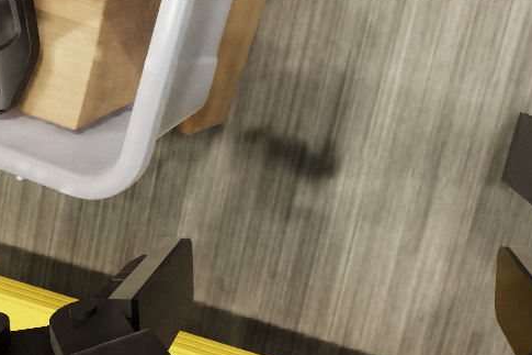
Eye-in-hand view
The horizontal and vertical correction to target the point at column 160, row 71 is 185 mm to the left and 34 mm up.
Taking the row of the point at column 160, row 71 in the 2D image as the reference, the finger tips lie below it.
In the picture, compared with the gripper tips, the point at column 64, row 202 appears higher.
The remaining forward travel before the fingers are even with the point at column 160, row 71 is 360 mm.
